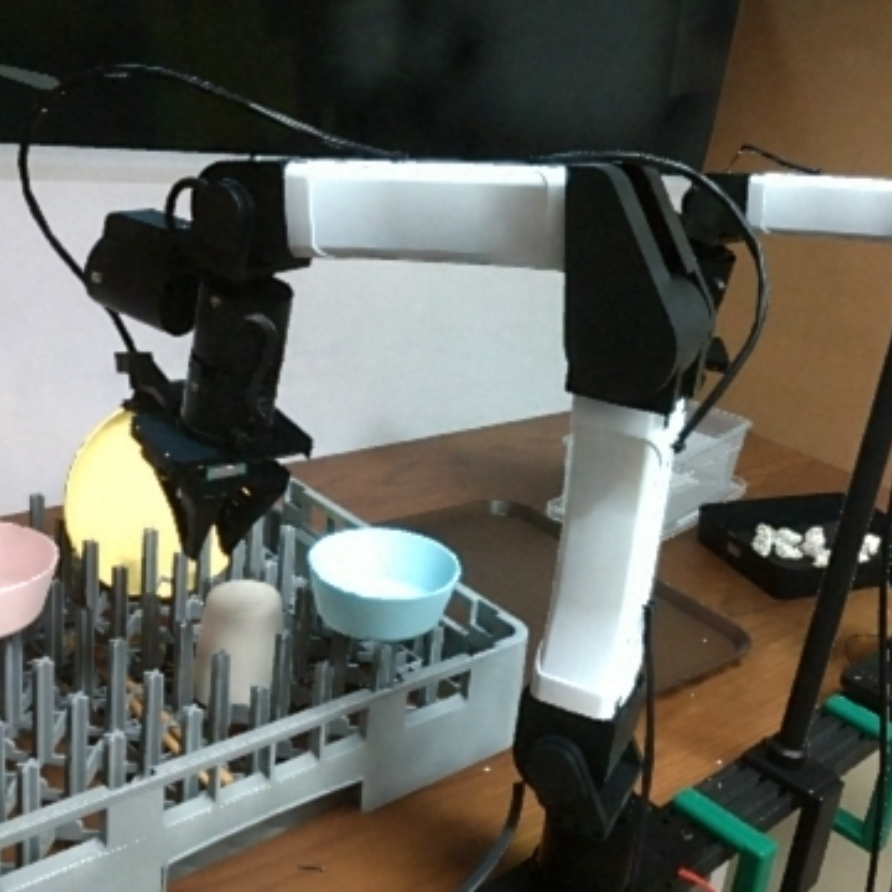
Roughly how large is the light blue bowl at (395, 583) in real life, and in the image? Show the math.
Actual span ≈ 10.7 cm
Edge pixels: (312, 585), (452, 585)
Span in pixels = 452 - 312 = 140 px
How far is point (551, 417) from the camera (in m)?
1.771
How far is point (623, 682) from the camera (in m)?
0.682
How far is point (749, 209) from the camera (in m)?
1.076
